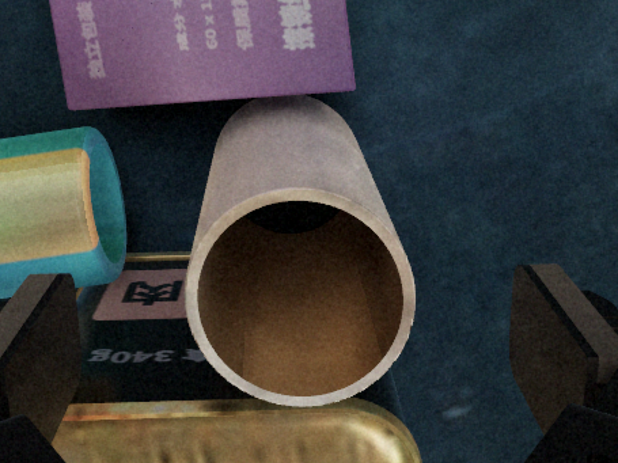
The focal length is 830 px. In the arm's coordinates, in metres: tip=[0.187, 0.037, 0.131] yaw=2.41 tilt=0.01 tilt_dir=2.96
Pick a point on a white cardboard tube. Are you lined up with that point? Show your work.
White cardboard tube: at (321, 306)
Where the gripper would land: (288, 166)
Offset right in the image ≈ 0.007 m
Offset up in the image ≈ -0.022 m
Image right, in the arm's axes = (cos(yaw), sin(yaw)) = (cos(2.41), sin(2.41)) = (-0.744, 0.668)
Image up, in the arm's axes = (-sin(yaw), cos(yaw)) = (-0.668, -0.744)
Move = offset right × image right + offset up × image up = 0.007 × (-0.744, 0.668) + (-0.022) × (-0.668, -0.744) = (0.009, 0.021) m
New position = tip + move = (0.187, 0.037) + (0.009, 0.021) = (0.196, 0.058) m
Length of the move = √(0.009² + 0.021²) = 0.023 m
Lined up (within 0.02 m)? 0.023 ≥ 0.02, so no
